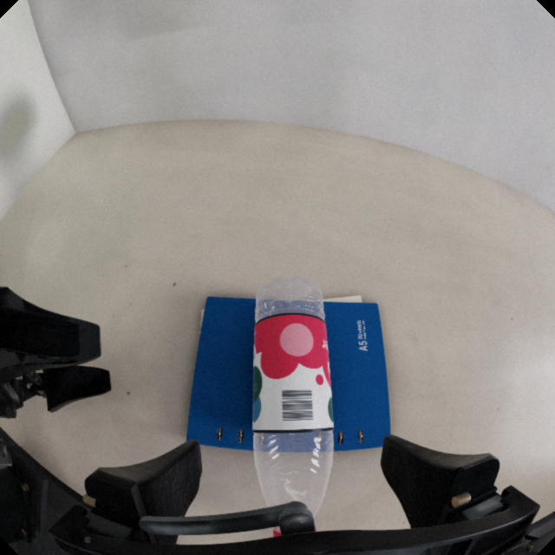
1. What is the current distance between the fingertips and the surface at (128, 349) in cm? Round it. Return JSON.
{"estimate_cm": 22}
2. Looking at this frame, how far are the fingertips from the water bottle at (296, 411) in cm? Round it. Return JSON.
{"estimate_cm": 4}
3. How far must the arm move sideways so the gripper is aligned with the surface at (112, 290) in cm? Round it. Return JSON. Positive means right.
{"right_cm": -22}
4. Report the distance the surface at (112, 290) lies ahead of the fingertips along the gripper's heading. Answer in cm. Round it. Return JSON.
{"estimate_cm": 16}
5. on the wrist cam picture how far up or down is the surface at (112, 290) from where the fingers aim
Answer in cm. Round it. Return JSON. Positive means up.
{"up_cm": 10}
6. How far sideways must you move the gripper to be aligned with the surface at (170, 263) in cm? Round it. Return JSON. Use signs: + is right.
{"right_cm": -14}
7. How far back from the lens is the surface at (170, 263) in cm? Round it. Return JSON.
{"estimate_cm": 31}
